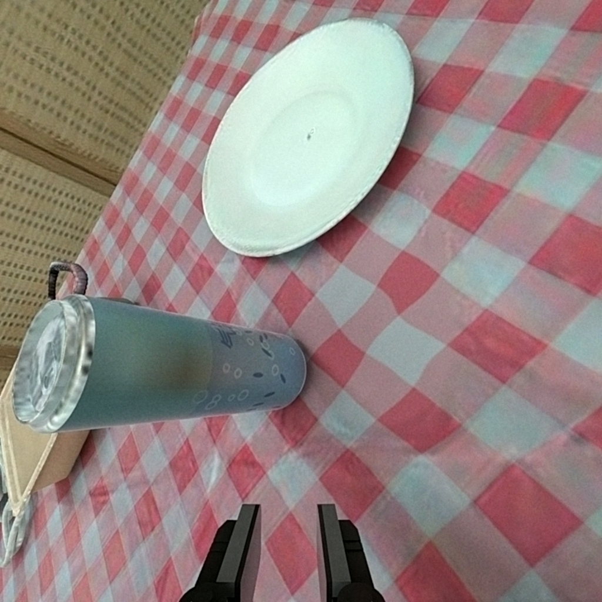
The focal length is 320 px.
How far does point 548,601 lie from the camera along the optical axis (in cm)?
13.4

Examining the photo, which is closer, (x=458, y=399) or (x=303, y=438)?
(x=458, y=399)

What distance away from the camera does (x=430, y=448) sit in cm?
17.1

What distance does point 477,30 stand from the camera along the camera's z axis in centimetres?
21.3

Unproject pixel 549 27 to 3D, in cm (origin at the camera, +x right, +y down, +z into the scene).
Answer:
(14.6, -16.1, 18.8)

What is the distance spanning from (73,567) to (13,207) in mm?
674

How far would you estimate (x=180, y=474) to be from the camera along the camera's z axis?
0.895ft

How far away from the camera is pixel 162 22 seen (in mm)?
674

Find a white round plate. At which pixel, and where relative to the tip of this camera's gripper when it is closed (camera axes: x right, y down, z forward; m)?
(298, 138), offset (0.002, -0.228, 0.162)

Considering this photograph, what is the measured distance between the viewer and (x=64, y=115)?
0.637 m

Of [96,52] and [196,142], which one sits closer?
[196,142]

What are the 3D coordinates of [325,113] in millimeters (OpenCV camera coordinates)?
(21, -155, 265)

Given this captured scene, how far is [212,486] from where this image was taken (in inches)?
9.83

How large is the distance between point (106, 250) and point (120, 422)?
411 millimetres

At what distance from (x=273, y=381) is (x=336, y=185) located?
148mm

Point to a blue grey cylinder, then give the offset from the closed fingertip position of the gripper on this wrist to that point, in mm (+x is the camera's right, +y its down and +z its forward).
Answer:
[183, 374], offset (-47, -54, 26)

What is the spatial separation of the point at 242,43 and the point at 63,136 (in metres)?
0.492

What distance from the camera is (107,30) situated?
62.3cm

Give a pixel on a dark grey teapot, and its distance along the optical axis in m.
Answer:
[64,266], 0.320 m

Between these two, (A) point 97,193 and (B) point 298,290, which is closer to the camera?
(B) point 298,290
